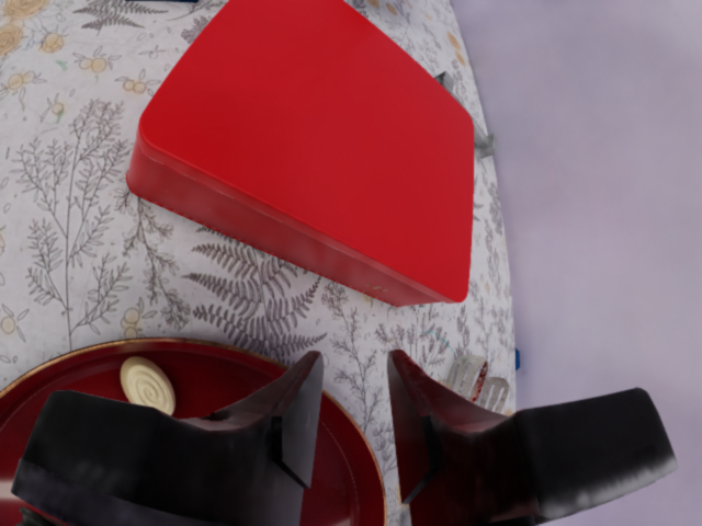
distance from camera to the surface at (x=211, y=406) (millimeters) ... 189
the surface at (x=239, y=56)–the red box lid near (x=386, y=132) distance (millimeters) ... 111
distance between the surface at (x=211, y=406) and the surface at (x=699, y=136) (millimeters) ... 567
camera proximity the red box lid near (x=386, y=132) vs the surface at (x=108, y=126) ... surface at (x=108, y=126)
